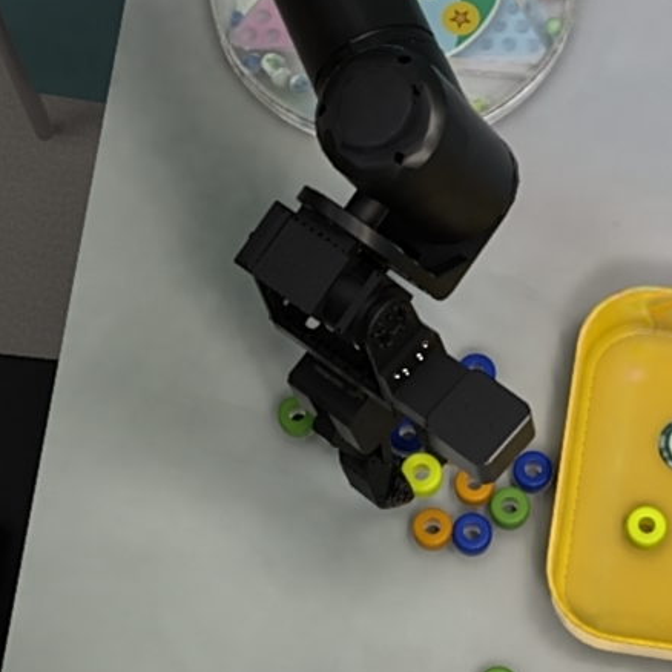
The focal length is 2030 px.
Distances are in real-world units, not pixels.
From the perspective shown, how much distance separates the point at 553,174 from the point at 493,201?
34.9 cm

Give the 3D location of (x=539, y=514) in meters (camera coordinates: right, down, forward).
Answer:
(0.140, 0.123, 1.390)

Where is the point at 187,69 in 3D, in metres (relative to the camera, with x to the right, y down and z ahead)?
(-0.110, -0.198, 1.527)

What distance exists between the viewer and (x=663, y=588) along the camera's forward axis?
1.364m

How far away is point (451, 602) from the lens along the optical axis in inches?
54.01

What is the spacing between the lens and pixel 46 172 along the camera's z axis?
7.636ft

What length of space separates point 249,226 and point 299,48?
0.347m

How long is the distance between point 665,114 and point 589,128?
0.186 ft

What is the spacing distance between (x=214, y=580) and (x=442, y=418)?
13.13 inches

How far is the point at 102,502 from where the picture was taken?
1.412 m

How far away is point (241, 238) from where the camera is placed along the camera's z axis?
4.842ft

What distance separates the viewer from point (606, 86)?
1.502 metres

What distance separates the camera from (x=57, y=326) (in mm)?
2261

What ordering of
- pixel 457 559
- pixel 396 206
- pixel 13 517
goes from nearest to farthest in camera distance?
1. pixel 396 206
2. pixel 457 559
3. pixel 13 517

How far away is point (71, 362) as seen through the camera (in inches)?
57.07

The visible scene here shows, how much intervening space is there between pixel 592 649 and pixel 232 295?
0.361 metres

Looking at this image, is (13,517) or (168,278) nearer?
(168,278)

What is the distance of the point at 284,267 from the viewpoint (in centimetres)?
110.4

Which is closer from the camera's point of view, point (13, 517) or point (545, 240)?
point (545, 240)

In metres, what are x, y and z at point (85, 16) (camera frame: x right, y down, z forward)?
(-0.246, -0.313, 2.017)

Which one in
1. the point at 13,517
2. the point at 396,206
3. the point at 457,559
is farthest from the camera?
the point at 13,517

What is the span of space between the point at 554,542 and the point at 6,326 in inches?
42.58

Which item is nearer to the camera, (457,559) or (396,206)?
(396,206)
